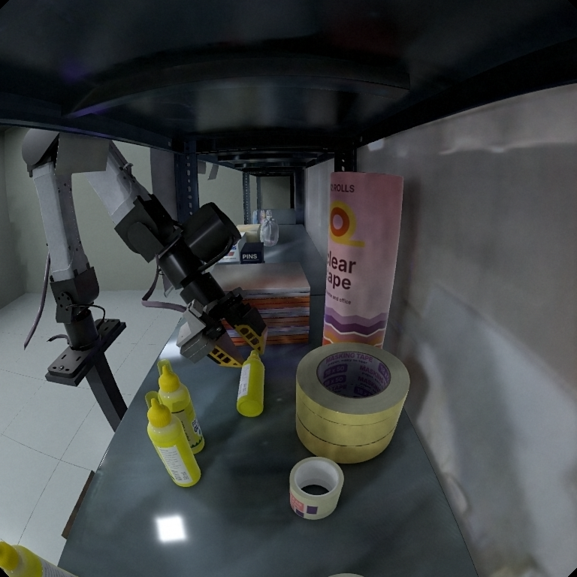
In this picture, how far from the camera is the glue bottle at pixel (176, 458) (cm)? Answer: Roughly 20.1 cm.
The tape roll at pixel (308, 439) from the tall pink tape pack at pixel (360, 212), distance (cm)? Answer: They're about 25.6 cm apart.
depth check: the surface at (88, 390) beyond the tall pink tape pack at pixel (360, 212)? Answer: Yes
